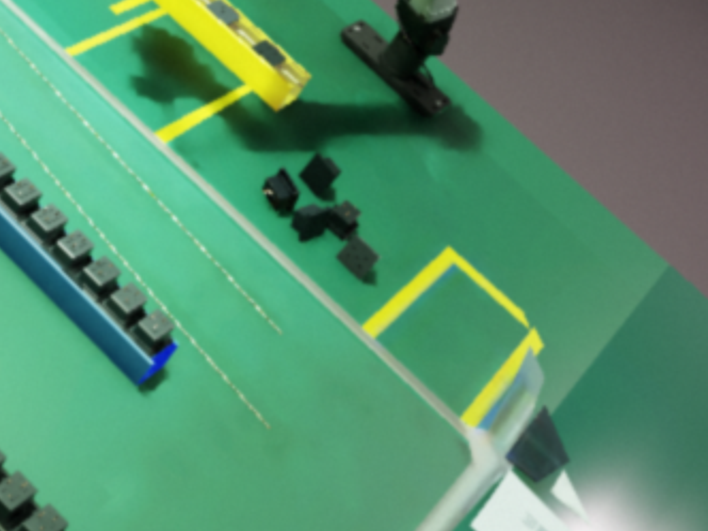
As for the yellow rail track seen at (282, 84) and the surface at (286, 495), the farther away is the yellow rail track seen at (282, 84).
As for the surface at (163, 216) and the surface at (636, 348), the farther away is the surface at (636, 348).
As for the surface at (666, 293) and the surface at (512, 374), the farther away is the surface at (666, 293).
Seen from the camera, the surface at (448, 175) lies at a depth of 2.18 m.
